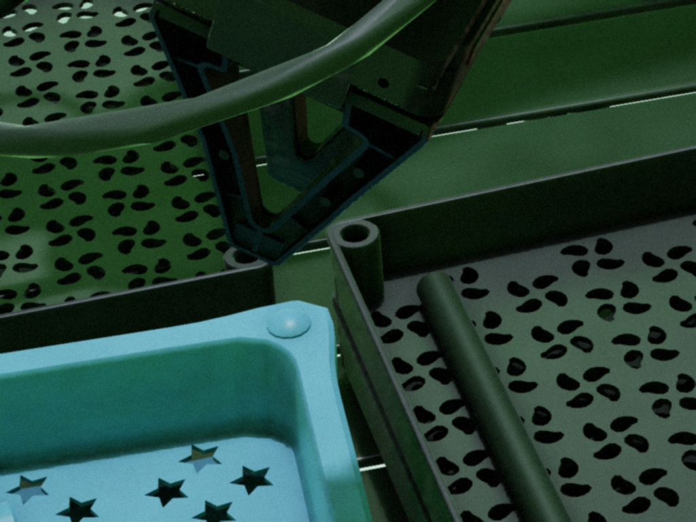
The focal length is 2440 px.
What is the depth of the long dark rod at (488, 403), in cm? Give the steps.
Physical size ≈ 1.2 cm
Opposite edges: (473, 411), (508, 393)
Apparent size = √((508 − 473)² + (411 − 393)²) = 39 px
Depth = focal length × physical size ÷ apparent size = 2440 × 1.2 ÷ 39 = 75.1 cm
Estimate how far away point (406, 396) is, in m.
0.711
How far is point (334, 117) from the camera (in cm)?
93.7
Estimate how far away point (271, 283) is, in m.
0.817
